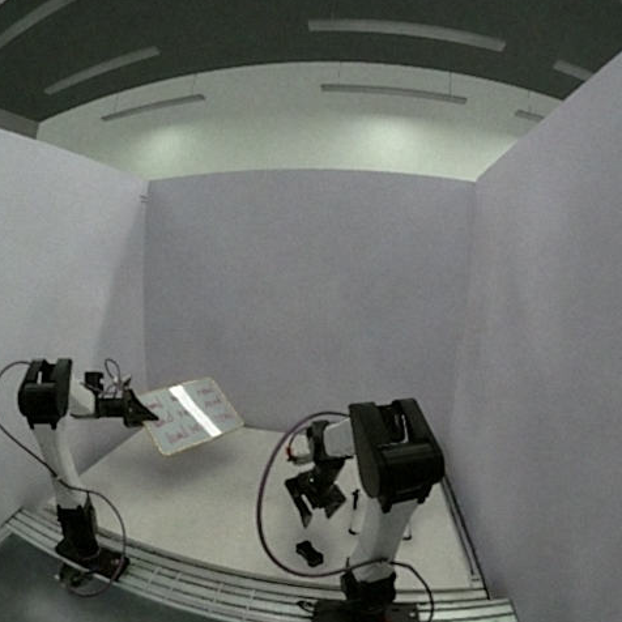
depth of the whiteboard @ column 195, row 410
Options: 62.9 cm | 98.1 cm | 152.9 cm
-> 98.1 cm
So how far away from us is the spot at column 507, row 272 in this picture?
Options: 78.5 cm | 327.5 cm | 160.3 cm | 38.4 cm
-> 78.5 cm
Camera-to-spot at column 324, row 378 range?
Options: 207.3 cm | 125.7 cm | 341.8 cm
-> 125.7 cm
Please report the distance between the lens and the spot at column 354, row 591.
Options: 144.1 cm | 96.2 cm | 42.8 cm | 64.2 cm
-> 42.8 cm
Of the spot at column 1, row 401 and the spot at column 256, row 194, which lies nearer to the camera?
Options: the spot at column 256, row 194 | the spot at column 1, row 401
-> the spot at column 1, row 401
distance from camera to the spot at column 324, row 278?
Options: 122.1 cm | 536.8 cm | 256.0 cm | 1125.7 cm
-> 122.1 cm
I'd like to know the distance between the spot at column 161, row 429 and the whiteboard @ column 195, row 410.
Options: 7.7 cm | 13.5 cm | 41.5 cm | 23.7 cm
-> 13.5 cm
